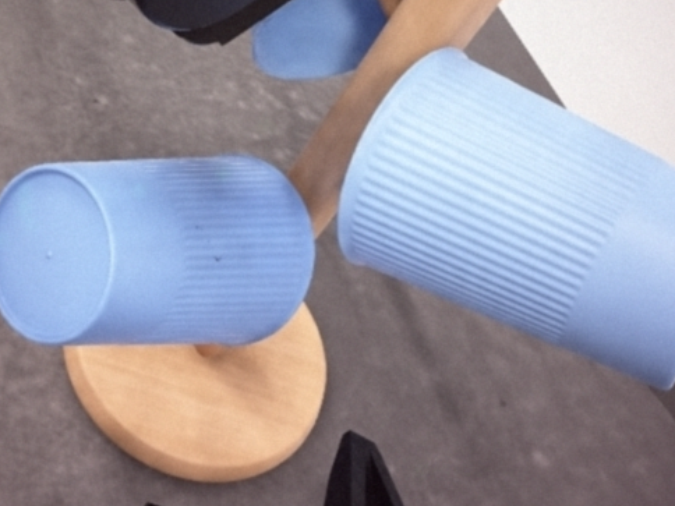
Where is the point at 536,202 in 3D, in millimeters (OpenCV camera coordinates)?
(57, -15, 226)

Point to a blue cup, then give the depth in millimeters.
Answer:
[52, 280], 236 millimeters

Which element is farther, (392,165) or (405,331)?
(405,331)

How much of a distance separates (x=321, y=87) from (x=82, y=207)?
445 millimetres

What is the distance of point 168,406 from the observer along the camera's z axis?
384 mm

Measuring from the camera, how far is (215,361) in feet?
1.359

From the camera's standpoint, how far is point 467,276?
242 millimetres

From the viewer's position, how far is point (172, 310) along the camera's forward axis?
25.3 centimetres

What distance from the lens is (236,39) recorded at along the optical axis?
2.075ft

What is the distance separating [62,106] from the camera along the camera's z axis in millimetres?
491

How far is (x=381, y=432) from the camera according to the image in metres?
0.463

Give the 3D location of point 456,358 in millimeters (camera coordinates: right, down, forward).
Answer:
(81, 73, 533)

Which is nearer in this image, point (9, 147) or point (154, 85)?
point (9, 147)

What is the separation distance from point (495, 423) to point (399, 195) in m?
0.315

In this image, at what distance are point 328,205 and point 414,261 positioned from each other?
3.25 inches

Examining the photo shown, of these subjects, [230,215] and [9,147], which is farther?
[9,147]

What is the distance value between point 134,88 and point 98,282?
34.2 centimetres

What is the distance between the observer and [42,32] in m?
0.523
